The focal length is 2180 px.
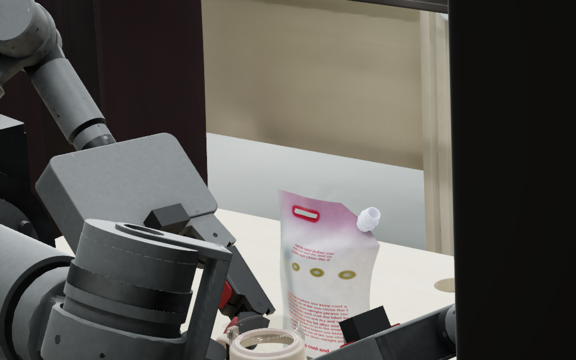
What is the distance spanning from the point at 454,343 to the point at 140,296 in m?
0.520

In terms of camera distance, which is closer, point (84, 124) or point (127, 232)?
point (127, 232)

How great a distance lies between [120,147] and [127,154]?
0.012 metres

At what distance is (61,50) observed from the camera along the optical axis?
2452mm

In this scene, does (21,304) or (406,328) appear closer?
(21,304)

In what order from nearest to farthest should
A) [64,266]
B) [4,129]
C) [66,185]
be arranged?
1. [64,266]
2. [4,129]
3. [66,185]

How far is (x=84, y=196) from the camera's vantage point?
2321 mm

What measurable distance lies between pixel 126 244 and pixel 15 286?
0.120 meters

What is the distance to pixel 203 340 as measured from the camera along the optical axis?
1.526 m

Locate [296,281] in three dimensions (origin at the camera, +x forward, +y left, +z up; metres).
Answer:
(2.396, -0.009, -0.112)

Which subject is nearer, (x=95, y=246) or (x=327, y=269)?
(x=95, y=246)

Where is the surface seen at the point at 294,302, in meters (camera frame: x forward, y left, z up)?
(2.405, -0.007, -0.135)

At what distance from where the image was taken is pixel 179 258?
1495 millimetres

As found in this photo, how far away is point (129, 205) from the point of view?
234.4 cm

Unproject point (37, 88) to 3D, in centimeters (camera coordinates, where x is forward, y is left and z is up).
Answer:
(243.1, 28.0, 10.3)

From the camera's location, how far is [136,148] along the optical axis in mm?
2403

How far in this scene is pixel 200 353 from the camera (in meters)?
1.526

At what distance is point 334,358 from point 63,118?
581 millimetres

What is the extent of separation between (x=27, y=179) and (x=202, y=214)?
0.652 meters

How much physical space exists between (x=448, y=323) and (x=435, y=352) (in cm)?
2.9

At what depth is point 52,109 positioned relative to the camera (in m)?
2.416

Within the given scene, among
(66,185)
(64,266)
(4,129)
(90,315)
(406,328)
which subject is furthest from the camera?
(66,185)

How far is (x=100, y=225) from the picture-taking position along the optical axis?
4.971ft
